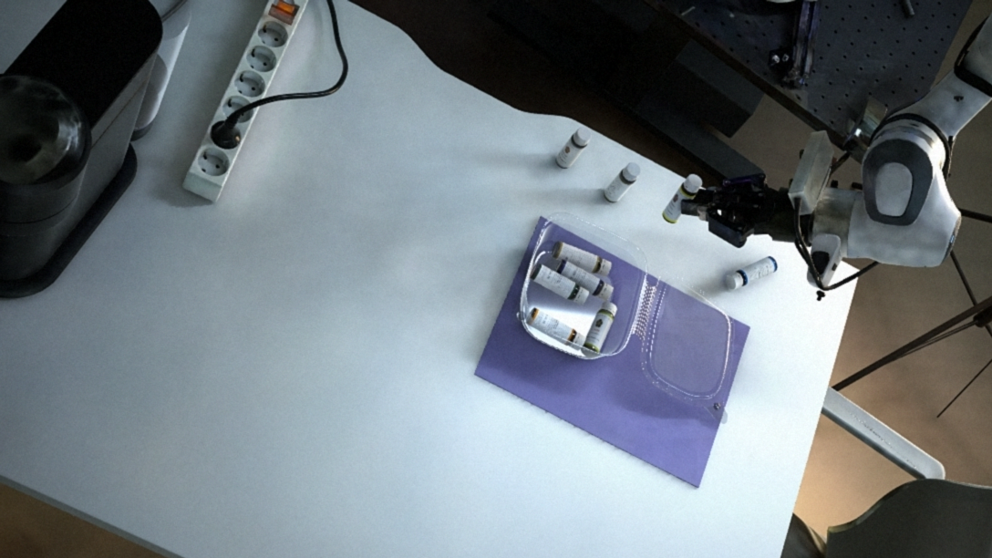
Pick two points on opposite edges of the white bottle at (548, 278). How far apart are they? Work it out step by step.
Real size ≈ 6.6 cm
Opposite edges: (532, 269), (576, 294)
Size in pixels = sqrt((576 - 532)^2 + (294 - 269)^2) = 51 px
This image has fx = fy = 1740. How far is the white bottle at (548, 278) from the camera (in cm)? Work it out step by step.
Distance = focal length * real size / size in pixels = 1740 * 6.6 / 51 = 225.2 cm
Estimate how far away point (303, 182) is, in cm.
220.0
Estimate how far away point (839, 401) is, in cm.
249.2
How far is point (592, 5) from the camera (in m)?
3.26
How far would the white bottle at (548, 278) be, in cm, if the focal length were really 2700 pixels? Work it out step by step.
Distance = focal length * real size / size in pixels = 2700 * 6.6 / 51 = 349.4 cm
